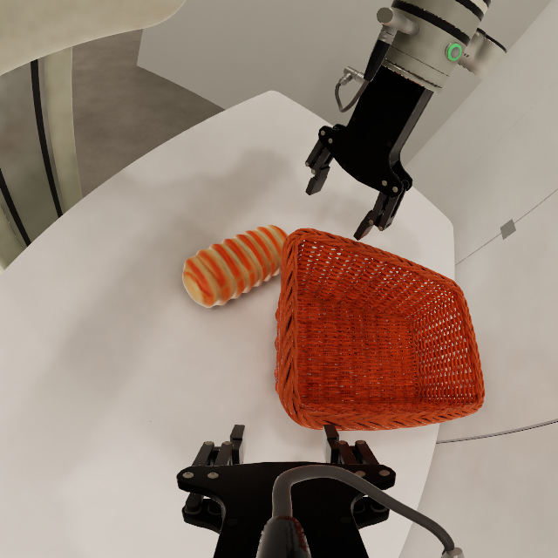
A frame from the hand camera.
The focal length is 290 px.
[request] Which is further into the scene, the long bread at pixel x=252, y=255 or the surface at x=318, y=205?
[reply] the surface at x=318, y=205
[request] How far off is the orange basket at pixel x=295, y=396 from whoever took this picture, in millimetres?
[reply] roughly 203 mm
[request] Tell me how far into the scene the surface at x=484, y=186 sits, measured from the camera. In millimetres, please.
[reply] roughly 613 mm
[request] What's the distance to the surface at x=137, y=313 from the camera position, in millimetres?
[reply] roughly 274 mm
